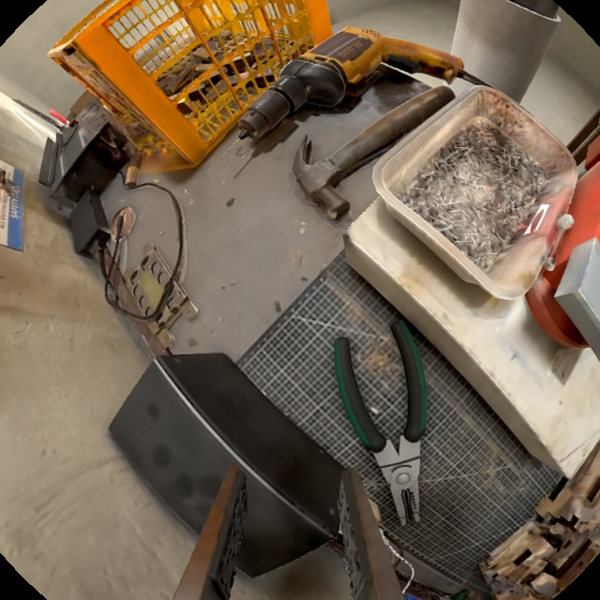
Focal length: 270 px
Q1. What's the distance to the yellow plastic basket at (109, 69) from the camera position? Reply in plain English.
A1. The photo places the yellow plastic basket at (109, 69) at a depth of 136 millimetres.

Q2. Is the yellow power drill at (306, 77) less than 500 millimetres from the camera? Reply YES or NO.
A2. YES

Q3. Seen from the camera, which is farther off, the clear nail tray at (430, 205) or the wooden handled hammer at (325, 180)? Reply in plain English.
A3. Seen from the camera, of the clear nail tray at (430, 205) and the wooden handled hammer at (325, 180) the further one is the wooden handled hammer.

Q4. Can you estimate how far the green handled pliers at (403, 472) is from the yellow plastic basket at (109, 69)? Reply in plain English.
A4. The actual distance between the yellow plastic basket at (109, 69) and the green handled pliers at (403, 472) is close to 459 millimetres.

